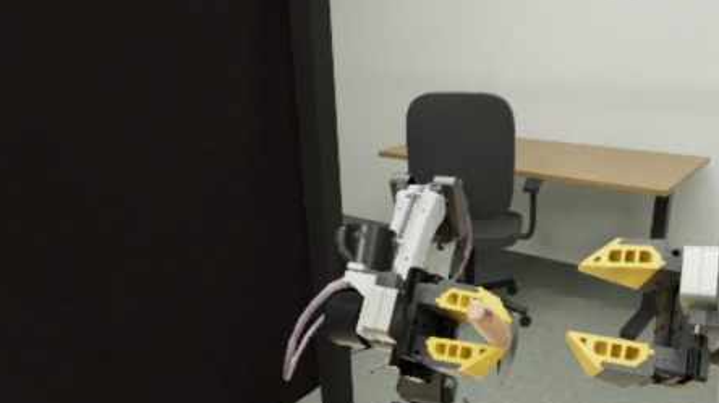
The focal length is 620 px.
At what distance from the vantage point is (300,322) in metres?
0.549

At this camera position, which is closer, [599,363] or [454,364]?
[599,363]

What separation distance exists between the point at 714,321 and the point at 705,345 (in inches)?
2.16

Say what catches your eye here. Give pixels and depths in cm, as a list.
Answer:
- wooden handled utensil (507, 340): 53.7 cm

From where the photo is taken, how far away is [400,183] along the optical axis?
853mm

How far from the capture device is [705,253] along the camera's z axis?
404 mm

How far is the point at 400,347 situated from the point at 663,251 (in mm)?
238

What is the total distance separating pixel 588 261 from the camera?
0.499 meters

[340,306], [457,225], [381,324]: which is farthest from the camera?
[457,225]

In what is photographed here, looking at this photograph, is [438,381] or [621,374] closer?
[621,374]

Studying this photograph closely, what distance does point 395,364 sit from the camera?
1.836ft

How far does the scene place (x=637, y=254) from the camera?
0.483 meters

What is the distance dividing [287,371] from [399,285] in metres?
0.133

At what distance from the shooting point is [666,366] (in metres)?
0.433

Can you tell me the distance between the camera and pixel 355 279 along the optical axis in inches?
21.22

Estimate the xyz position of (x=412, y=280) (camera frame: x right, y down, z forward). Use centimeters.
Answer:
(5.0, 7.6, 58.6)

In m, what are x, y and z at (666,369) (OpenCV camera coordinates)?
(0.226, 0.124, 0.432)

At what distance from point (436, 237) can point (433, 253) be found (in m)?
0.054
